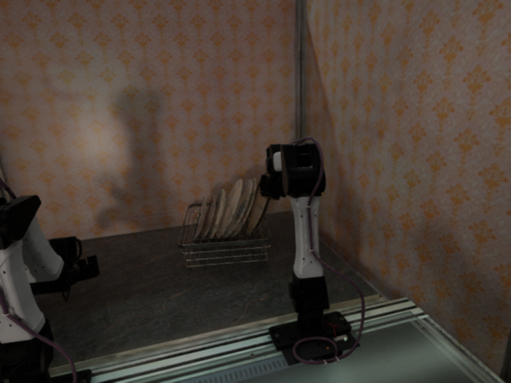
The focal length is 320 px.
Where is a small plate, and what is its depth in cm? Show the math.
Pixel: (211, 214)
Endpoints: (203, 237), (214, 199)
Size in the image = √((214 - 203)² + (237 - 199)²) = 40 px
Real size ≈ 15.4 cm
Depth = focal length × real size / size in the image = 320 × 15.4 / 40 = 123.2 cm
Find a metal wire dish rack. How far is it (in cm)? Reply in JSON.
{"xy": [229, 243], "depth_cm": 104.4}
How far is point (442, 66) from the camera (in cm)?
71.9
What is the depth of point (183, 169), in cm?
139.9
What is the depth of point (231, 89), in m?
1.354
